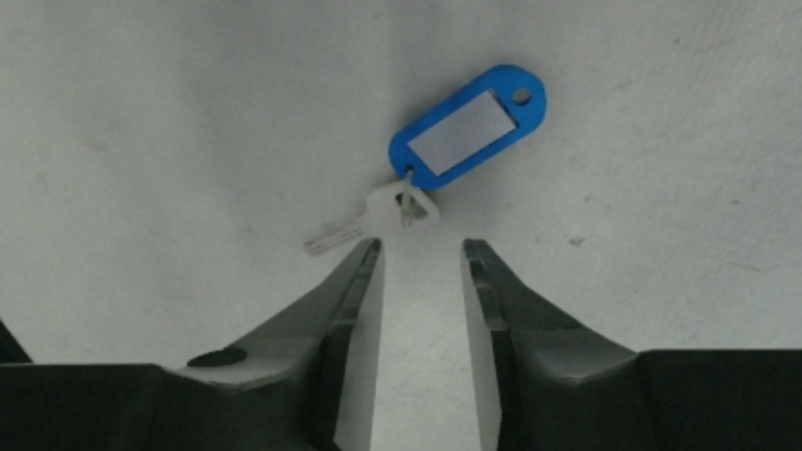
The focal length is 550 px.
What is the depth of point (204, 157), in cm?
16.7
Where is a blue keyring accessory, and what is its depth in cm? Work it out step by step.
Pixel: (459, 148)
Endpoints: (403, 179), (537, 75)
Apparent size = √((537 − 403)² + (179 − 75)²) = 170 px
Real size ≈ 4.7 cm
Depth = focal length × real size ÷ apparent size = 550 × 4.7 ÷ 170 = 15.2 cm
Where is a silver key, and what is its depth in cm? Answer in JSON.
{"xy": [380, 202], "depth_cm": 17.4}
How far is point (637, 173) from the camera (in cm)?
17.3
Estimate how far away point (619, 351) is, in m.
0.077
